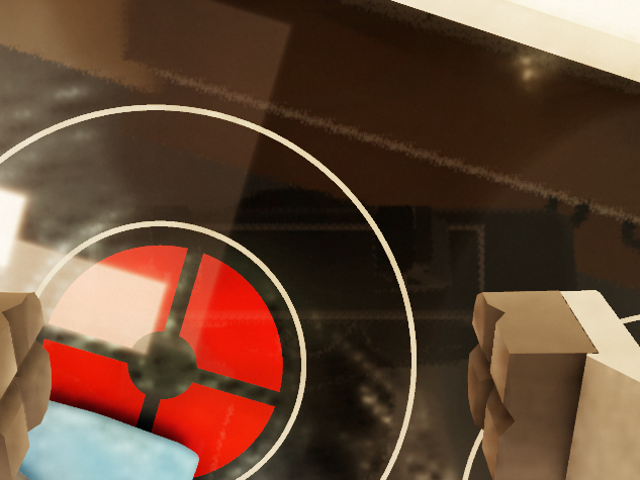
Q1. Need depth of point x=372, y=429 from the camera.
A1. 17.2cm

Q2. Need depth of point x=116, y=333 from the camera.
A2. 16.8cm

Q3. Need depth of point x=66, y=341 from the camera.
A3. 16.8cm

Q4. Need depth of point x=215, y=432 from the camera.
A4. 17.1cm

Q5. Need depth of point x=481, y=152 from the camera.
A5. 16.5cm

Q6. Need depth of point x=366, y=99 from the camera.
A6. 16.3cm

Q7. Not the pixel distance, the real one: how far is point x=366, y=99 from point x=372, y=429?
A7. 6.9cm

